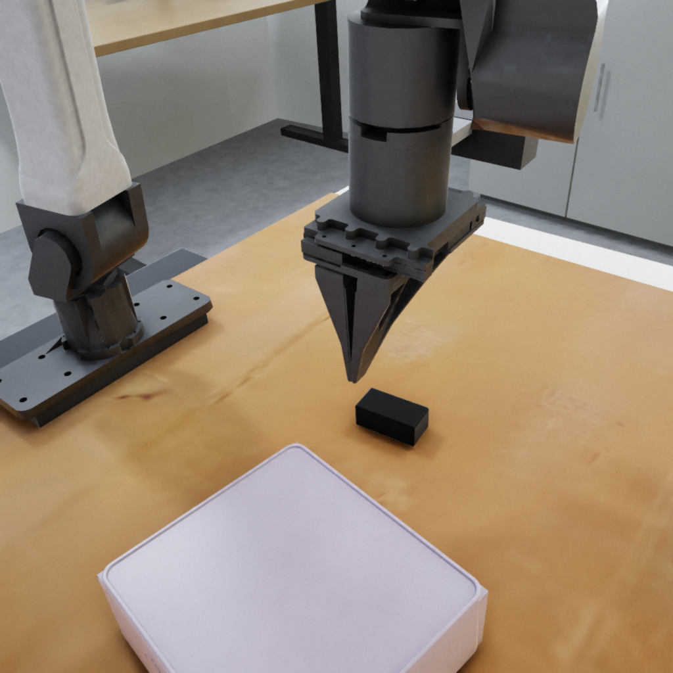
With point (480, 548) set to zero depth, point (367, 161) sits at -64mm.
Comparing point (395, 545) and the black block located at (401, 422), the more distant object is the black block located at (401, 422).
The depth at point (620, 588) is 389mm.
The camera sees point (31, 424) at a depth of 536mm.
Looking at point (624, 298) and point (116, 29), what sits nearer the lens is point (624, 298).
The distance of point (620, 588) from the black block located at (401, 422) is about 174mm.
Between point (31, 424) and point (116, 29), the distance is 1759mm.
